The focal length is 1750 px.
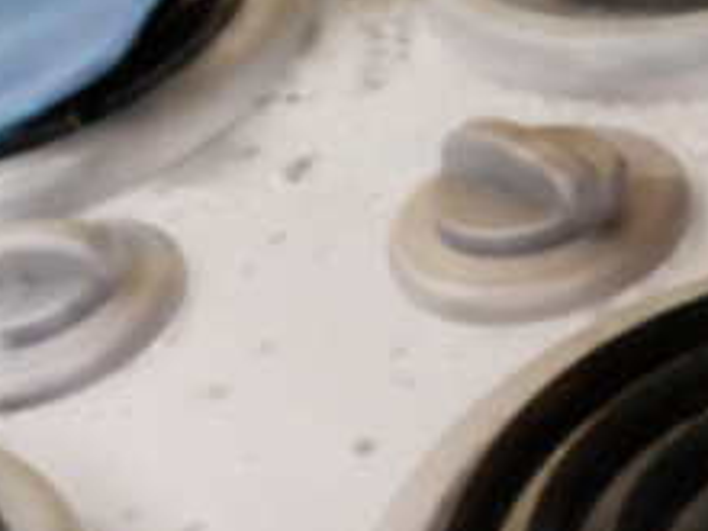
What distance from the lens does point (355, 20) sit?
400 millimetres

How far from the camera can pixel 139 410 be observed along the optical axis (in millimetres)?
301

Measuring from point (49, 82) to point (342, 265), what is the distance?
0.083 meters

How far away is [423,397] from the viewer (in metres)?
0.281

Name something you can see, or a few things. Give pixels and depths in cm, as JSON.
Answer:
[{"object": "stove knob", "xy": [14, 300], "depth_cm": 32.1}]

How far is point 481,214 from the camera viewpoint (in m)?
0.298

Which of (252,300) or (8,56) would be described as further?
(8,56)

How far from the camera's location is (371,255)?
0.319 m

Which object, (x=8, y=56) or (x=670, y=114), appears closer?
(x=670, y=114)

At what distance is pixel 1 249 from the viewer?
32.2cm

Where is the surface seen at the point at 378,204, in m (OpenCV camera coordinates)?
(0.005, -0.012, 0.332)

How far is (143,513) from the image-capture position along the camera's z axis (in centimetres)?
27.8

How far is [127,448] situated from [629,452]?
95 mm

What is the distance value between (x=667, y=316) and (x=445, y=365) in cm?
4.9

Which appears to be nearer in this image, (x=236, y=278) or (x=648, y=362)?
(x=648, y=362)

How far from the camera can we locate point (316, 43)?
397 mm

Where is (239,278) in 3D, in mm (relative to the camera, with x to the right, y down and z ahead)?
(-21, 2, 326)

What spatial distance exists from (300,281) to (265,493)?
5.6 centimetres
